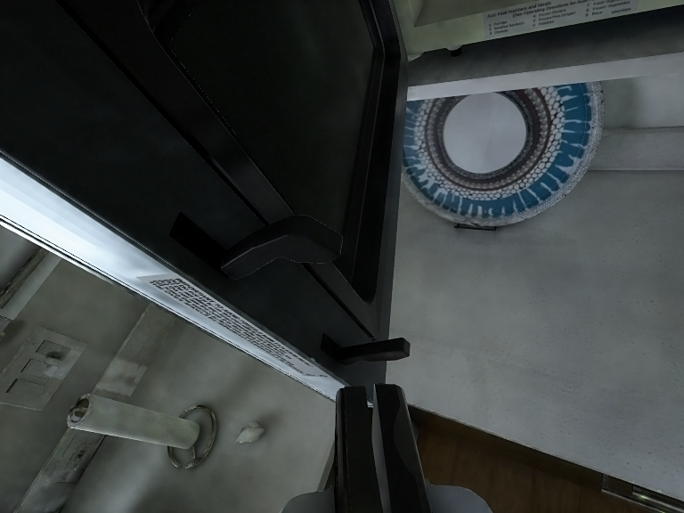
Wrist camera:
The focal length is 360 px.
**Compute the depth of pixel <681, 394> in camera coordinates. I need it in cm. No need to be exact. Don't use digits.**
fifty-seven centimetres

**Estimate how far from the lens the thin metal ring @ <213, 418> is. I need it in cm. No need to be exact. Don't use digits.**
eighty-seven centimetres

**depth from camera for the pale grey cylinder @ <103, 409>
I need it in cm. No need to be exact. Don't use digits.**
sixty-seven centimetres

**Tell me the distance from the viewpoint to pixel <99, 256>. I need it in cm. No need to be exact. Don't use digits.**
nine centimetres

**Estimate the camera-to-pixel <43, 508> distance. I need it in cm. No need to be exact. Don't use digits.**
eighty-seven centimetres

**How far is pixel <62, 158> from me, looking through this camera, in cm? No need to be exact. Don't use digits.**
seven centimetres

